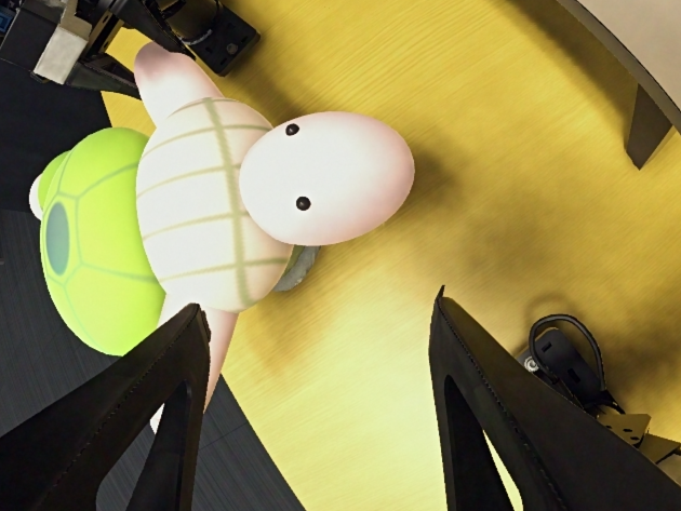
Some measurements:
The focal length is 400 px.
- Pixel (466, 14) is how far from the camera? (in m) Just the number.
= 0.340
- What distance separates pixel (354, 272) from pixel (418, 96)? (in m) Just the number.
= 0.177
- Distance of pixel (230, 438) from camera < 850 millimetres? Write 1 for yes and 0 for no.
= 0
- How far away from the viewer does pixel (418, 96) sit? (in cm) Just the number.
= 35.2
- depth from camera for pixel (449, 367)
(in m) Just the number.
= 0.079
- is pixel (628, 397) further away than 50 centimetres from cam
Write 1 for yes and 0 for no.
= 0
